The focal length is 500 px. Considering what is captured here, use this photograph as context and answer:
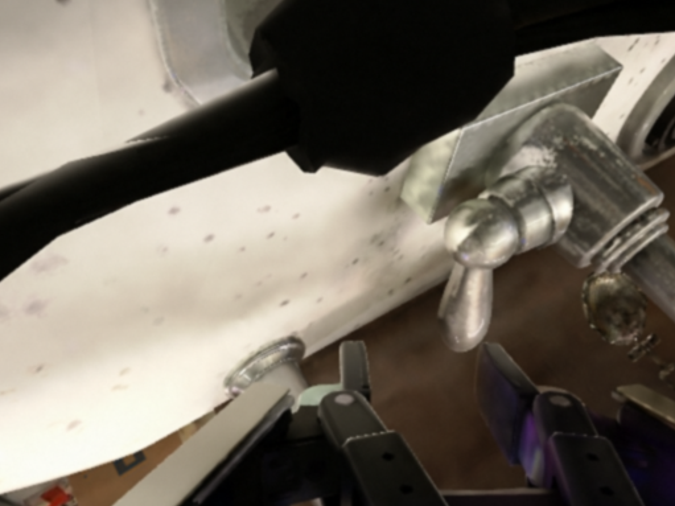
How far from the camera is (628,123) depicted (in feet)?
0.96

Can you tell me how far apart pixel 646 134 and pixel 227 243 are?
267 mm

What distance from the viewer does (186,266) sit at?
0.16 metres

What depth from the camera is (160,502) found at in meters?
0.08

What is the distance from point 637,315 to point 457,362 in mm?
98

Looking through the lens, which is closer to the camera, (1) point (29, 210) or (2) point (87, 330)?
(1) point (29, 210)

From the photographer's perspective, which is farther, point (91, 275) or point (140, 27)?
point (91, 275)

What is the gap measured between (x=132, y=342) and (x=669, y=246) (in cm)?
18.5

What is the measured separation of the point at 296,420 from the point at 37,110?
0.09 meters

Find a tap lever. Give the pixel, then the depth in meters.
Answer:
(465, 299), 0.185 meters

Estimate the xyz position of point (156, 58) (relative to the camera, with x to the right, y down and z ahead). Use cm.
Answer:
(-3.8, -4.1, 10.7)

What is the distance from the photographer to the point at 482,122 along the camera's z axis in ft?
0.54

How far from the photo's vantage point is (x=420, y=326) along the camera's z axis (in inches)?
11.74

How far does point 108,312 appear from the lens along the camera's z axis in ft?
0.52

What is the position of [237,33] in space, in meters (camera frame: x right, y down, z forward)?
(-0.025, -0.055, 0.127)

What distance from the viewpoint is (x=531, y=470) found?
12.3 centimetres

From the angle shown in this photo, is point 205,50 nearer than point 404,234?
Yes

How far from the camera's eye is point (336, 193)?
18.0 cm
